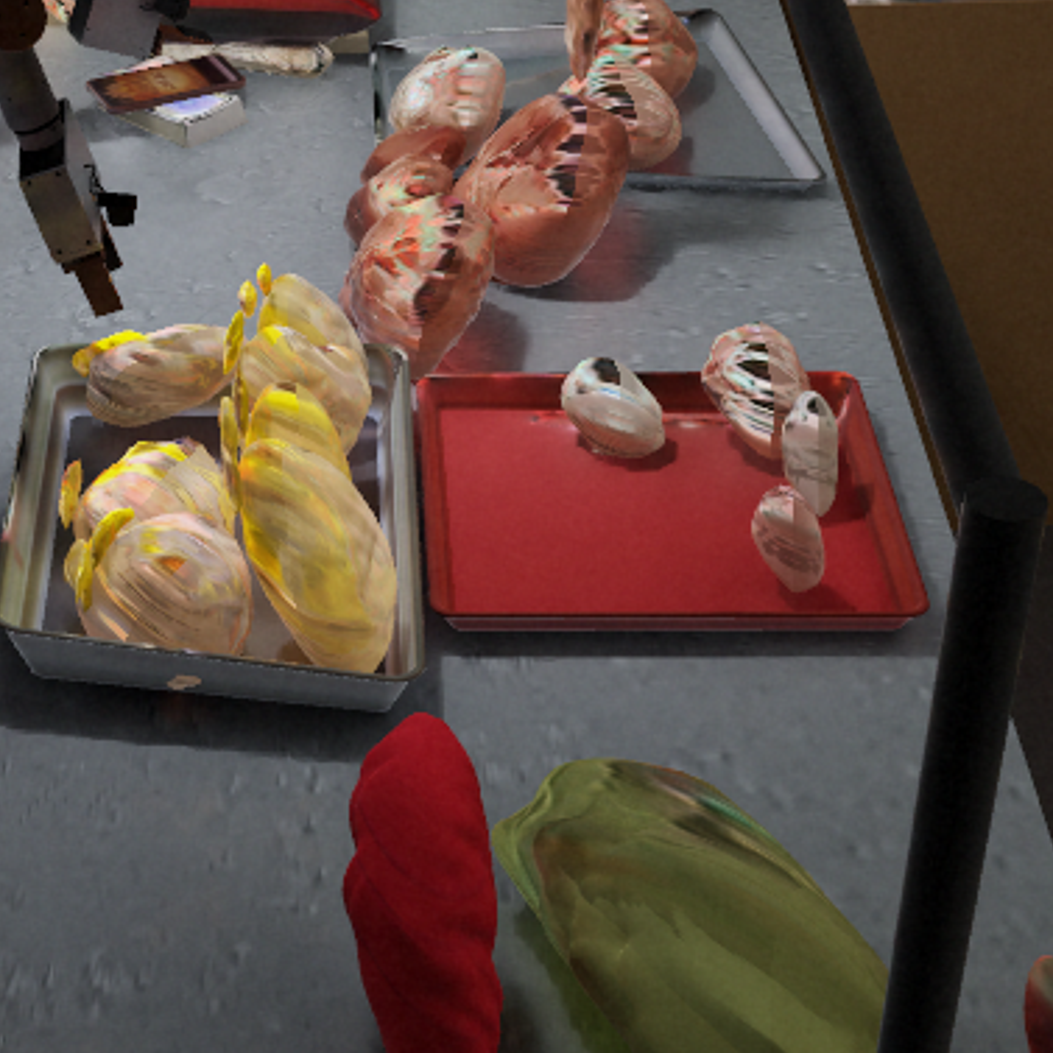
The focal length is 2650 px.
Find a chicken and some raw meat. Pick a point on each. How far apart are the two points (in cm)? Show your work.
Chicken: pixel (177, 356), depth ≈ 246.0 cm
Raw meat: pixel (411, 266), depth ≈ 257.6 cm
Difference in the image plane ≈ 23.7 cm
Depth difference = 257.6 − 246.0 = 11.6 cm
Distance = √(difference in the image plane² + depth difference²) = √(23.7² + 11.6²) = 26.4 cm
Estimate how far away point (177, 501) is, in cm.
228.8
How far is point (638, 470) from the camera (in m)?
2.514
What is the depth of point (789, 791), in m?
2.155
